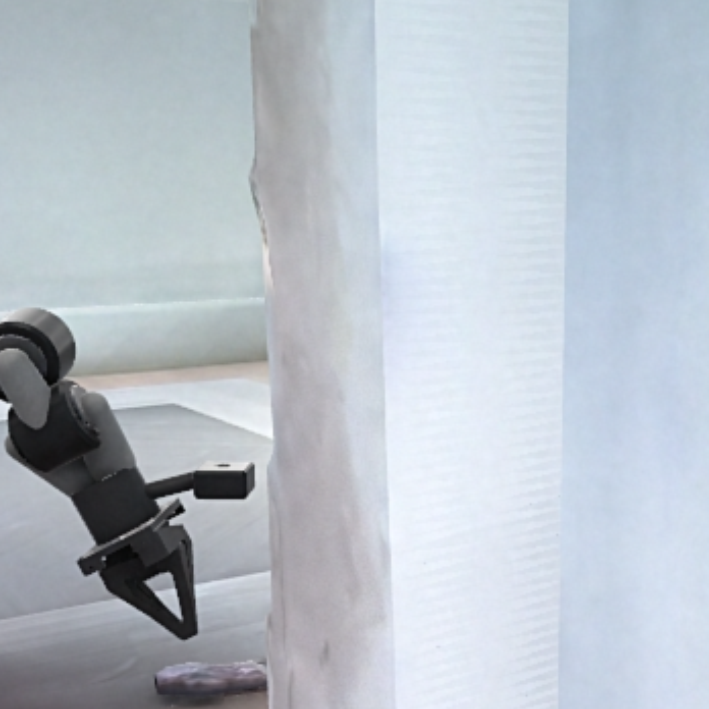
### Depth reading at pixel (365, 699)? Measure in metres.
0.521

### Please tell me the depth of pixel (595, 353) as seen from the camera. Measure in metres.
0.510

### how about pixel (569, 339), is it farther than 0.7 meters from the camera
No.

